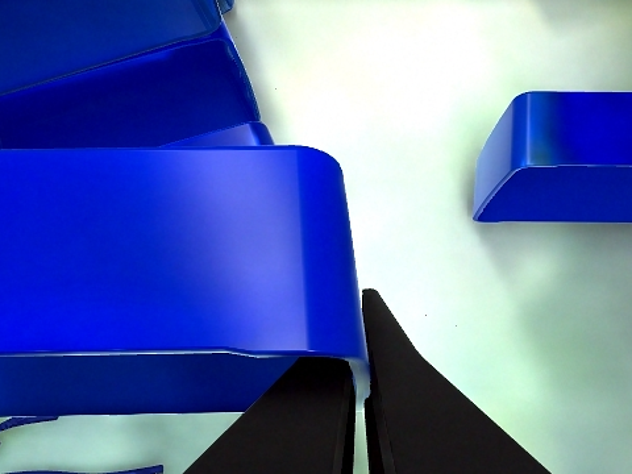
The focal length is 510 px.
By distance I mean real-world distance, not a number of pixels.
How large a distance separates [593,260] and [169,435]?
0.222 m

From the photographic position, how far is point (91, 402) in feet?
0.443

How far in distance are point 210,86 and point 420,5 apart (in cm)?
12.9

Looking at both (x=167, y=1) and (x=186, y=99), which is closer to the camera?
(x=167, y=1)

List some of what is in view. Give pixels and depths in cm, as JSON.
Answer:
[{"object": "blue case", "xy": [618, 173], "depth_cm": 24.9}]

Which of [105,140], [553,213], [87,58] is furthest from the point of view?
[105,140]

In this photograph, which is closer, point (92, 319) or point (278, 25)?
point (92, 319)

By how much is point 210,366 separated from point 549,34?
0.262 m

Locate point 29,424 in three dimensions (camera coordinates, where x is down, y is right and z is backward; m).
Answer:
(0.087, -0.132, -0.249)

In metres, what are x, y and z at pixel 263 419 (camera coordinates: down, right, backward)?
(0.022, -0.006, -0.063)

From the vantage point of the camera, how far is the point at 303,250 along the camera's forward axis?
6.8 centimetres

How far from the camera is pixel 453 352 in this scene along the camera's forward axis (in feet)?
0.794

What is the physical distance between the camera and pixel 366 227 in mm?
261

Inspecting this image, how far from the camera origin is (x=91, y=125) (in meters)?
0.277

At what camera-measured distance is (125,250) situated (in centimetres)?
7.0

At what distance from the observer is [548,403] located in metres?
0.233

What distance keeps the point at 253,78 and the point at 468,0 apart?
13.2 cm

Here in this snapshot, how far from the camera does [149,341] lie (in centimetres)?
6.4
